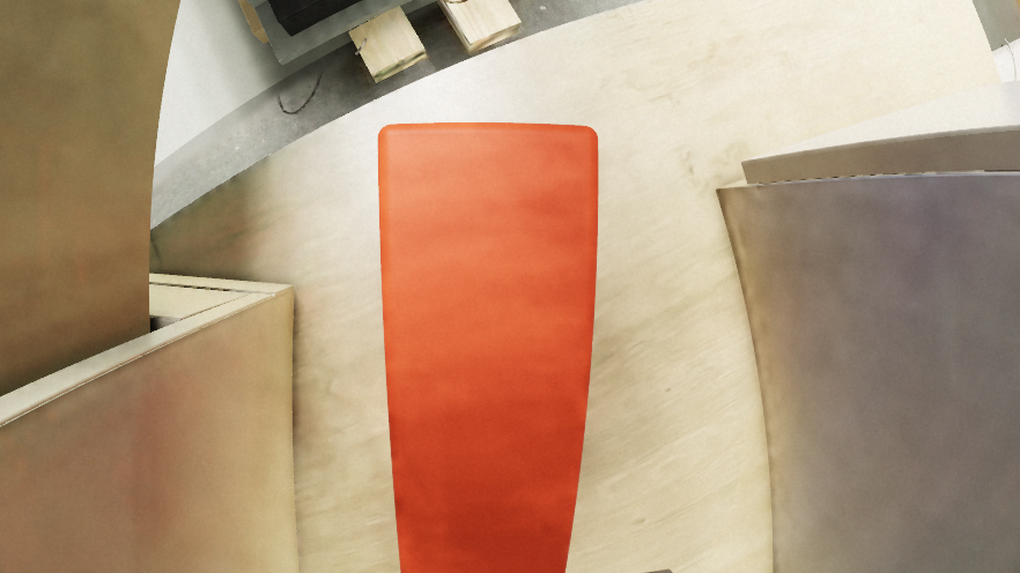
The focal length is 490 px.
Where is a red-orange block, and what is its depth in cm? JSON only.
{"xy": [468, 560], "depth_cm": 11.7}
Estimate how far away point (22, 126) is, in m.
0.10
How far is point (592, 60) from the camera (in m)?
0.29
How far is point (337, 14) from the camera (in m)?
0.93
